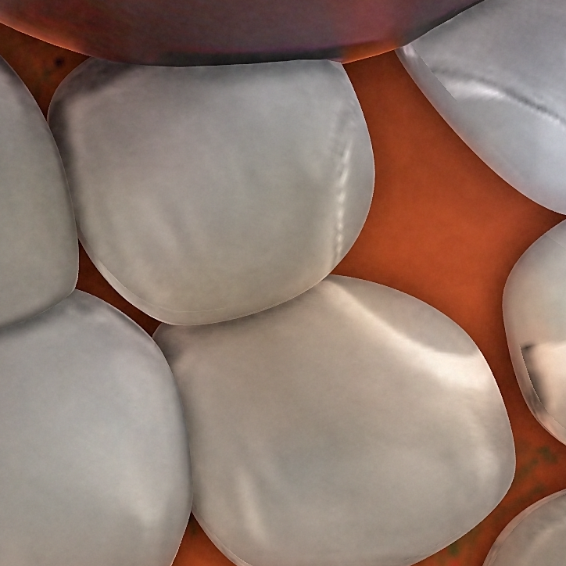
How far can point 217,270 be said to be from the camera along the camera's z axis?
37.5cm

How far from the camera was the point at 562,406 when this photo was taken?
0.39 metres

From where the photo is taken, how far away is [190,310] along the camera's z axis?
380 millimetres

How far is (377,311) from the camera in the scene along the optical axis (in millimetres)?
390

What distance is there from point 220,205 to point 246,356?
0.04 metres

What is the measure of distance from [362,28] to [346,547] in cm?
12.7

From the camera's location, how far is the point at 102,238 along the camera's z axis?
0.39 m

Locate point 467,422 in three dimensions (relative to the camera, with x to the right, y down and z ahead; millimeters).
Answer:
(45, 34, 375)

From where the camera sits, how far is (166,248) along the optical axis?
0.38 metres

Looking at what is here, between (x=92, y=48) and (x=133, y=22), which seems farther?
(x=92, y=48)

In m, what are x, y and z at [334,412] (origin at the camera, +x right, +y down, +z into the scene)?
(0.013, 0.032, 0.374)

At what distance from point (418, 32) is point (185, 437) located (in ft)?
0.39

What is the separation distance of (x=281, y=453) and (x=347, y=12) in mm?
107

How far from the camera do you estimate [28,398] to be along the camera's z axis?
0.37m

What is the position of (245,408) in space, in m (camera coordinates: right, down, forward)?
(-0.009, 0.031, 0.379)

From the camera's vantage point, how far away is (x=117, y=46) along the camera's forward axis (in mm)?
384

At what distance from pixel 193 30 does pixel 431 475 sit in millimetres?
122

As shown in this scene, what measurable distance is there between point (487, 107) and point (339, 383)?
79 millimetres

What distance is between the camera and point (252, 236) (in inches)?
14.73
